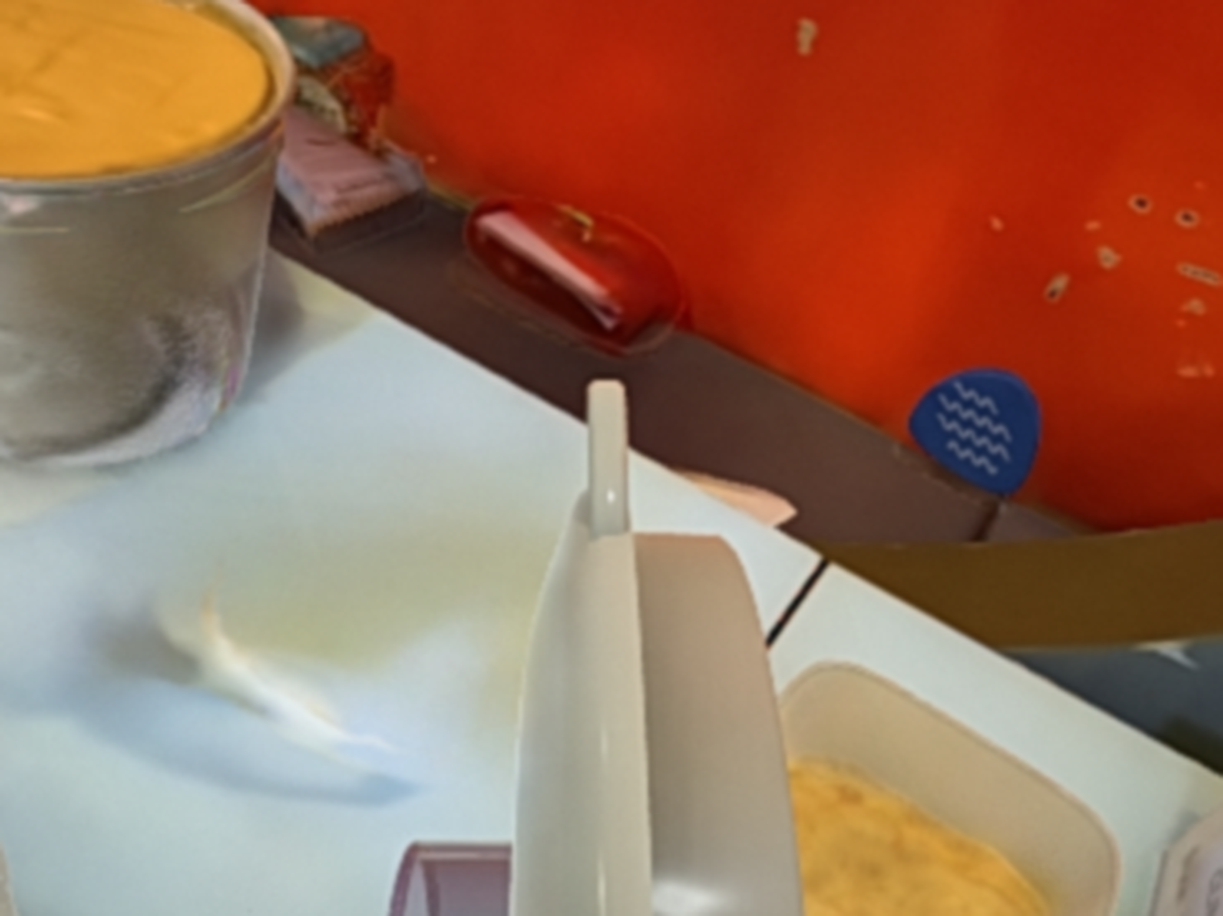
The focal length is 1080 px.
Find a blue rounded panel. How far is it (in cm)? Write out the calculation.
Location: (989, 405)
Opposite edges: (947, 377), (1020, 485)
Span in pixels = sqrt((1020 - 947)**2 + (485 - 377)**2) = 130 px
Real span ~ 17.3 cm
Distance = focal length * real span / span in pixels = 1080 * 17.3 / 130 = 143.7 cm
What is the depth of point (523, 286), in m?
1.45
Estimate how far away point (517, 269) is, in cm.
144.0
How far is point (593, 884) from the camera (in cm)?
8.5
